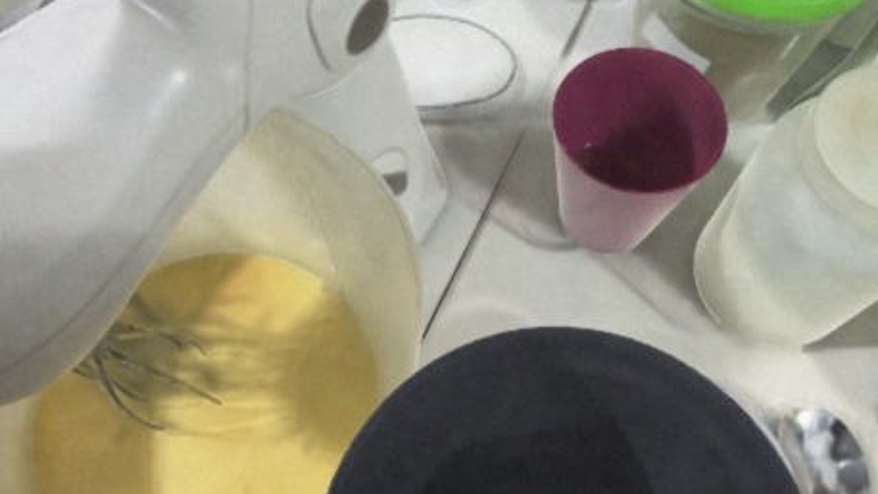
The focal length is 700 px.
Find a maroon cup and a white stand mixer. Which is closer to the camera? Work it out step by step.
Maroon cup: at (608, 200), depth ≈ 35.6 cm
White stand mixer: at (152, 116), depth ≈ 22.0 cm
Comparison: 22.0 < 35.6
Closer to the camera: white stand mixer
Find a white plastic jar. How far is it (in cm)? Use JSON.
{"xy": [798, 287], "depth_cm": 34.3}
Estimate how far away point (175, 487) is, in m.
0.33
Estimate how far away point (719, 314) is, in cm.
41.4
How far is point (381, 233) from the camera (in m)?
0.31
